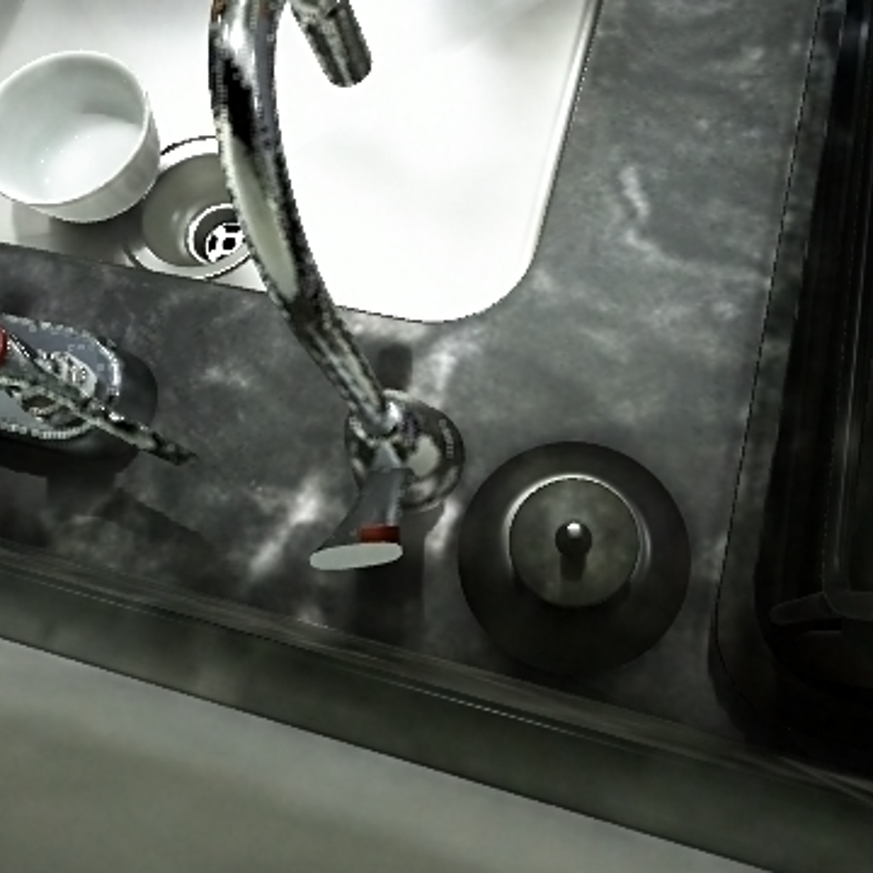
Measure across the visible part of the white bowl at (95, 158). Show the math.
Actual span ≈ 11.8 cm
Edges: (66, 51), (66, 220)
Apparent span = 220 - 51 = 169 px
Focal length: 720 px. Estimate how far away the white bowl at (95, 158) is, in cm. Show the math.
Depth = focal length * actual span / apparent span = 720 * 11.8 / 169 = 50.3 cm
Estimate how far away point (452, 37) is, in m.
0.51
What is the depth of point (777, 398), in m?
0.24
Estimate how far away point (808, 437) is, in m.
0.25
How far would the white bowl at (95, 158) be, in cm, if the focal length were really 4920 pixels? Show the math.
Depth = focal length * actual span / apparent span = 4920 * 11.8 / 169 = 343.5 cm
